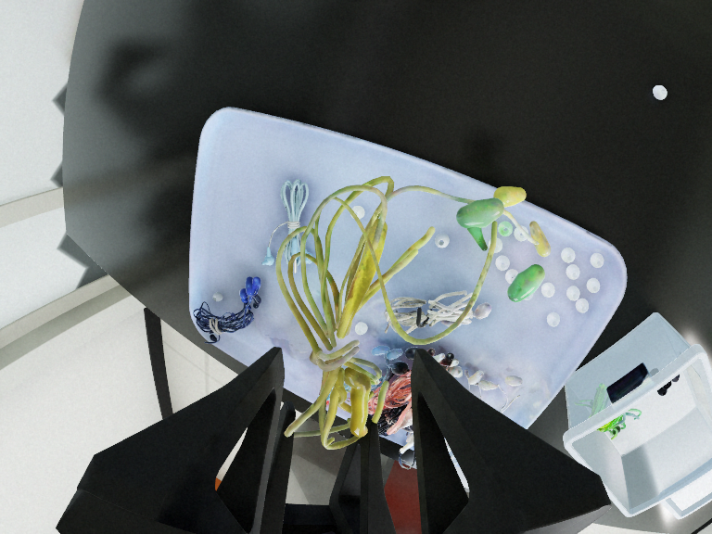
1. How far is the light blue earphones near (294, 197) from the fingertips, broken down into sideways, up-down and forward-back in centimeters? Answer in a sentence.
To touch the light blue earphones near (294, 197), the robot must shift its gripper 5.0 cm to the left, 1.2 cm up and 17.1 cm forward.
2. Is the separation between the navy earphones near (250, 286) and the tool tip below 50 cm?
yes
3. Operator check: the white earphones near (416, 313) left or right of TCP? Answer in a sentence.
Horizontally, the white earphones near (416, 313) are offset from the gripper to the right.
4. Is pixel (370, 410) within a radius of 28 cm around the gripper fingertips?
yes
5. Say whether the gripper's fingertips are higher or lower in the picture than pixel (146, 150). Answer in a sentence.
The gripper's fingertips are lower in the picture.
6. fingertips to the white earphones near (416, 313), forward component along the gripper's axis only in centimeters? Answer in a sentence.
Projected onto the approach axis, the distance from the fingertips to the white earphones near (416, 313) comes to 11.3 cm.
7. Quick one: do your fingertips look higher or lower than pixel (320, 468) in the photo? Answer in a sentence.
In the photo, the fingertips appear higher than pixel (320, 468).
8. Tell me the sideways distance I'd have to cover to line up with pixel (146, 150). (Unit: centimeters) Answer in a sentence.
For the fingers to line up with pixel (146, 150), the hand should shift 24.8 cm to the left.
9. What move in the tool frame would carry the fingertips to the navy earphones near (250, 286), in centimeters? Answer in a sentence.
In the end effector's own frame, reaching the navy earphones near (250, 286) takes a move of 9.8 cm to the left, 7.1 cm down and 17.1 cm forward.
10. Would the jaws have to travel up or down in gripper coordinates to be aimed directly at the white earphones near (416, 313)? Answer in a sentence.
For pointing at the white earphones near (416, 313), the required vertical shift in gripper coordinates is down.
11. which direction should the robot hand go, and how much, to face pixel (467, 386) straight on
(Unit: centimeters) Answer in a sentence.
For a straight-on approach to pixel (467, 386), shift the end effector 10.1 cm to the right and 13.8 cm down.
